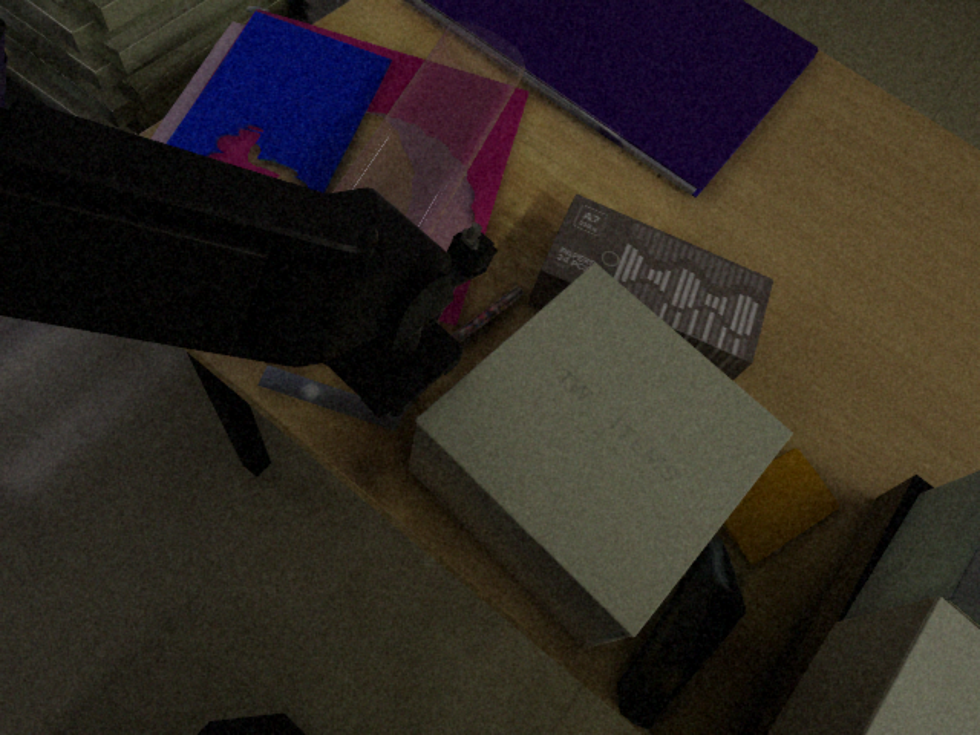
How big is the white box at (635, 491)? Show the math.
Real size ≈ 24.2 cm
Edges: (505, 341), (743, 615)
Size in the image = √((743 - 505)² + (615 - 341)²) = 363 px
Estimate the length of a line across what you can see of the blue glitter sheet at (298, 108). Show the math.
Real size ≈ 15.0 cm
Edges: (211, 77), (356, 129)
Size in the image = √((356 - 211)² + (129 - 77)²) = 154 px
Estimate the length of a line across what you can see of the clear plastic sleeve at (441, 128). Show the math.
Real size ≈ 8.6 cm
Edges: (396, 102), (479, 150)
Size in the image = √((479 - 396)² + (150 - 102)²) = 96 px
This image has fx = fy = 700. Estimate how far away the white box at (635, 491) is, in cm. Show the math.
Distance = focal length × real size / size in the image = 700 × 24.2 / 363 = 46.7 cm
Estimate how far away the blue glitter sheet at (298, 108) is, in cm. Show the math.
Distance = focal length × real size / size in the image = 700 × 15.0 / 154 = 68.2 cm
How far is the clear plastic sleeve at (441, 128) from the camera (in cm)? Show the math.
Distance = focal length × real size / size in the image = 700 × 8.6 / 96 = 62.7 cm
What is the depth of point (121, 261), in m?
0.278
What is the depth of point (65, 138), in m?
0.267
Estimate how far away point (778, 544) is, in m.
0.565
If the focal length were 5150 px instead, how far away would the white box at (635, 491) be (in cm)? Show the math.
Distance = focal length × real size / size in the image = 5150 × 24.2 / 363 = 343.3 cm
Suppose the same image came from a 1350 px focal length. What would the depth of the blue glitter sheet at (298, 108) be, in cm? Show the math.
Distance = focal length × real size / size in the image = 1350 × 15.0 / 154 = 131.5 cm
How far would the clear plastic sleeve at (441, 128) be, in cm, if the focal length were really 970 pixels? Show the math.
Distance = focal length × real size / size in the image = 970 × 8.6 / 96 = 86.9 cm
